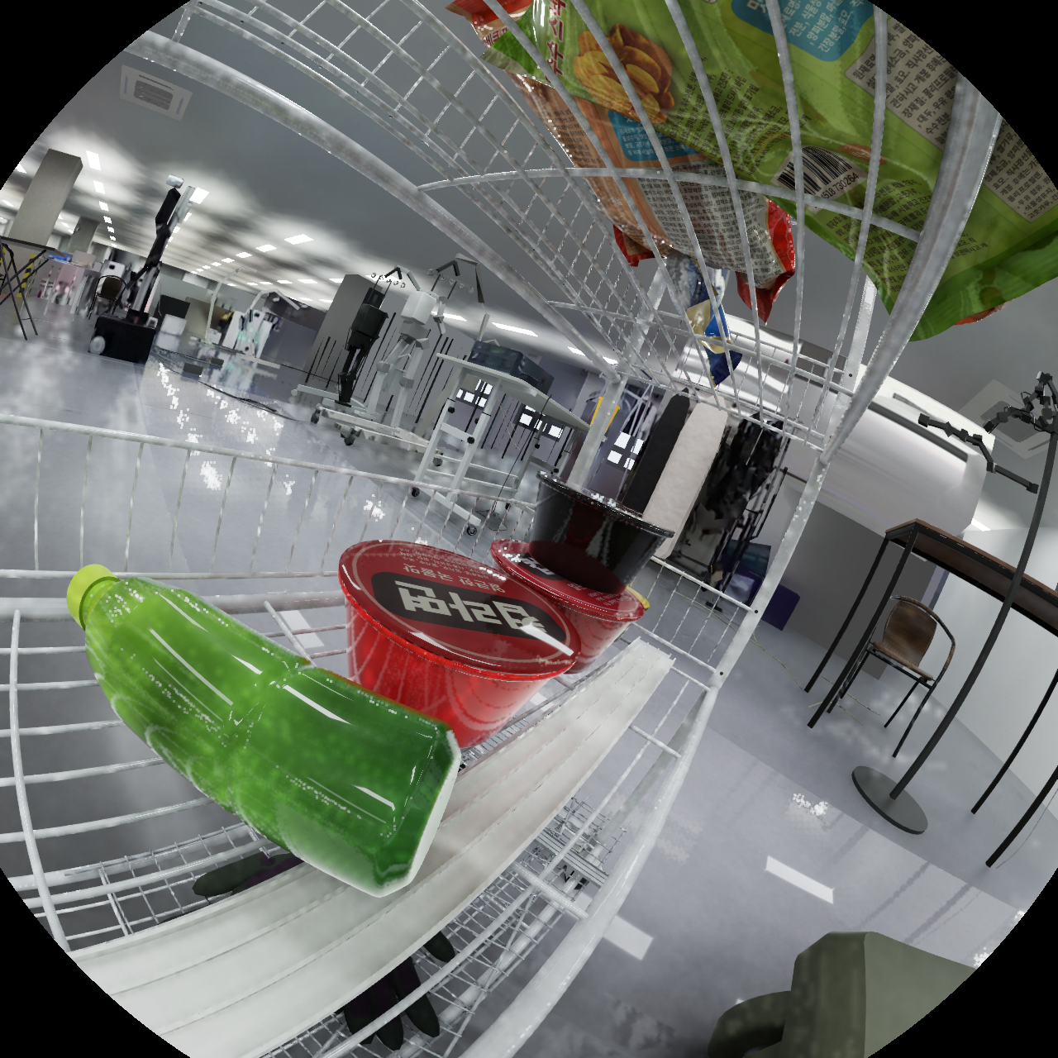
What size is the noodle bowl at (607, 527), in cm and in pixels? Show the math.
Real size ≈ 9.6 cm
Edges: (534, 514), (645, 564)
Apparent size = √((645 - 534)² + (564 - 514)²) = 122 px
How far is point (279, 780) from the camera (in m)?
0.08
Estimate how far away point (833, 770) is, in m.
1.06
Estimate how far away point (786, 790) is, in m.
0.88
